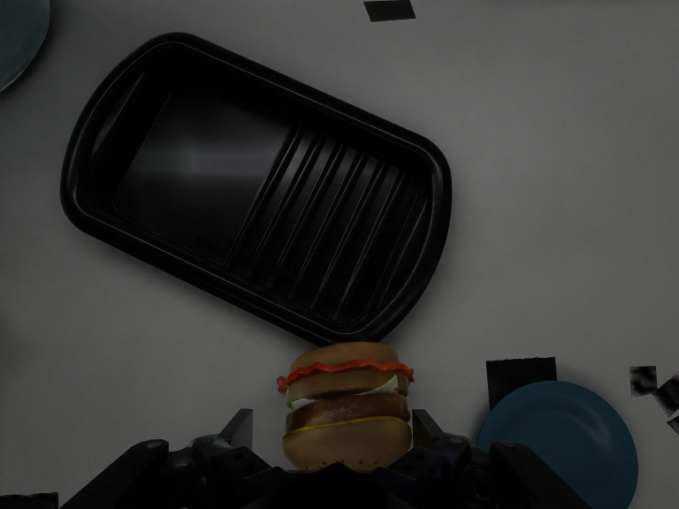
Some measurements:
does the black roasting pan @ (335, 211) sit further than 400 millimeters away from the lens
No.
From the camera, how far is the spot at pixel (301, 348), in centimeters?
22.6 centimeters.
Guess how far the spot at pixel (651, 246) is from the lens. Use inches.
9.2 inches.
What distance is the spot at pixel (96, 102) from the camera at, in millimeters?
214 millimeters.
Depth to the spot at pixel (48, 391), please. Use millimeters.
223 millimeters.
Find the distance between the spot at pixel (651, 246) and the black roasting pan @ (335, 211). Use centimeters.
23.1 centimeters.
